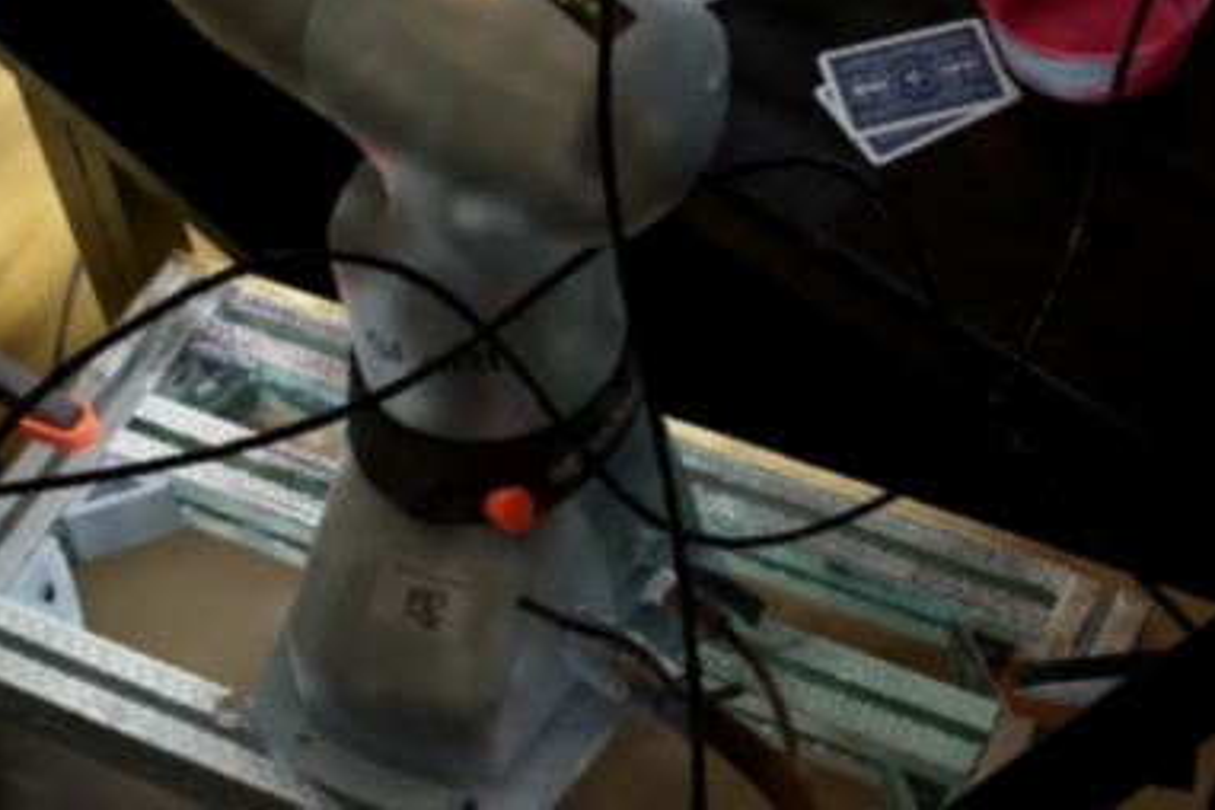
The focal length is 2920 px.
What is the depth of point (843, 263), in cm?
144.4
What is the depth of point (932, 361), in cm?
149.2
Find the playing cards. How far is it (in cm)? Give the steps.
Pixel: (951, 84)
Edge pixels: (835, 118), (991, 44)
Apparent size = √((991 - 835)² + (118 - 44)²) = 173 px
True size ≈ 9.4 cm
Distance = focal length × true size / apparent size = 2920 × 9.4 / 173 = 158.7 cm
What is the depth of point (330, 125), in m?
1.951
